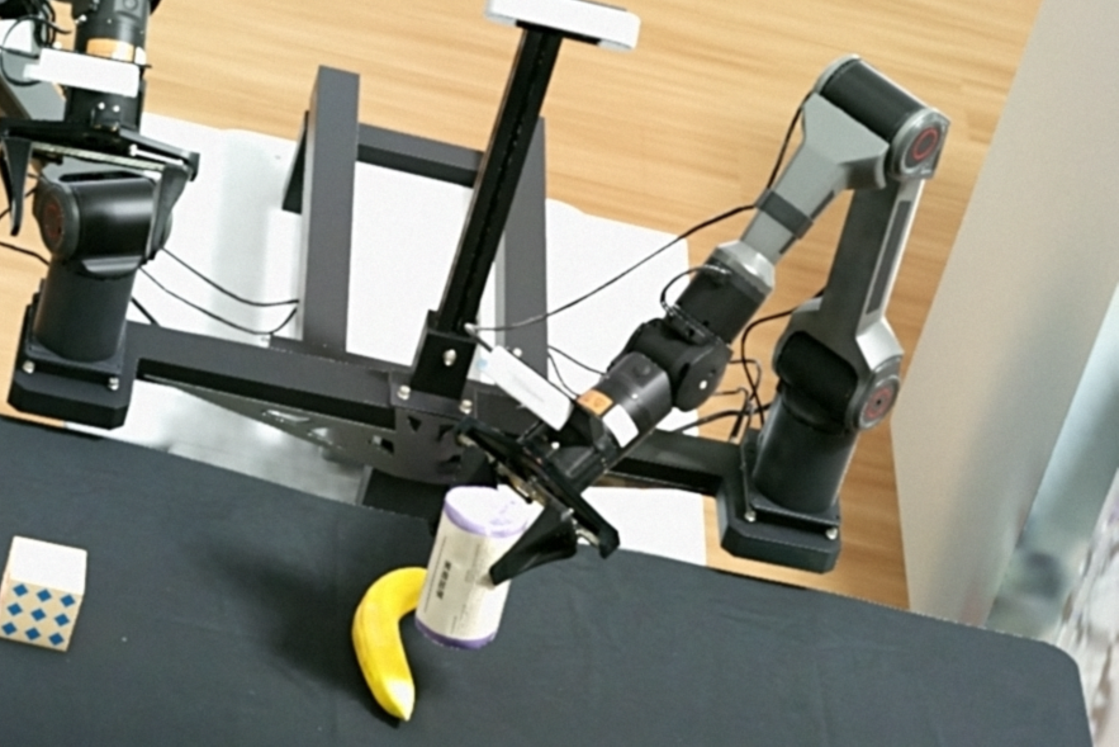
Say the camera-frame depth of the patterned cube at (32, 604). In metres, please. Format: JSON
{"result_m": 3.96}

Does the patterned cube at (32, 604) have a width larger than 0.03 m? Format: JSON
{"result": true}

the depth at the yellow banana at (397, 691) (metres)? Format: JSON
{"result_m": 4.01}

